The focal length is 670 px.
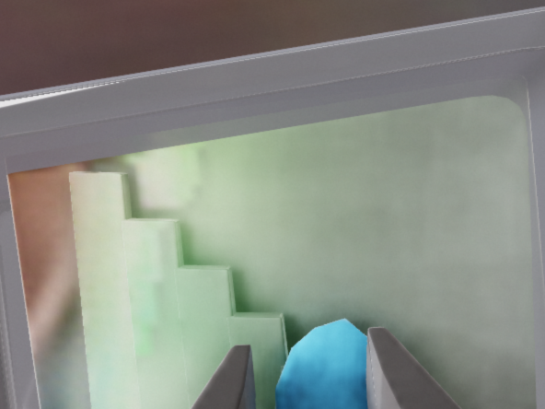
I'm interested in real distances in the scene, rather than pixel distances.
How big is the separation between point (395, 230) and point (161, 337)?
4.6 cm

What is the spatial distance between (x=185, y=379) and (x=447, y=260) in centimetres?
5.1

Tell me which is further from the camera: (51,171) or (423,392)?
(51,171)

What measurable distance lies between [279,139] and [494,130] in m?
0.038

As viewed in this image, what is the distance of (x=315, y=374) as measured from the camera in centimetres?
11.3

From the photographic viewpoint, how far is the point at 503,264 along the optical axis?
0.117 metres

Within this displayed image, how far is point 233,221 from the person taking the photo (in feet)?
0.397

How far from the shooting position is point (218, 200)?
12.1 centimetres

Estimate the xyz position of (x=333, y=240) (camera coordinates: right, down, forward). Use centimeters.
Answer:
(1.1, 0.7, 11.9)

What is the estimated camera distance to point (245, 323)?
118 mm

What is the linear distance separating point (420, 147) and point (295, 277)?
3.2 centimetres

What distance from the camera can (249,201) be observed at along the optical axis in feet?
0.395

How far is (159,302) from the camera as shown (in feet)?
0.393

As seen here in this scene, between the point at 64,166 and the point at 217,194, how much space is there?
0.029 metres

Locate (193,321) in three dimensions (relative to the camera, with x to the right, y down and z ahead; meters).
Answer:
(-0.014, 0.021, 0.119)

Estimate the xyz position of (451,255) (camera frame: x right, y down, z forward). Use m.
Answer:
(0.032, 0.009, 0.117)

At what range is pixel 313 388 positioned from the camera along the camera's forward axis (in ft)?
0.370

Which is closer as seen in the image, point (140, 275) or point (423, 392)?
point (423, 392)

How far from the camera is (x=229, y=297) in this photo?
0.118 m

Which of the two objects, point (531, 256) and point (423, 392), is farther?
point (531, 256)

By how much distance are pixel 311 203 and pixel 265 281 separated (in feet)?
0.054
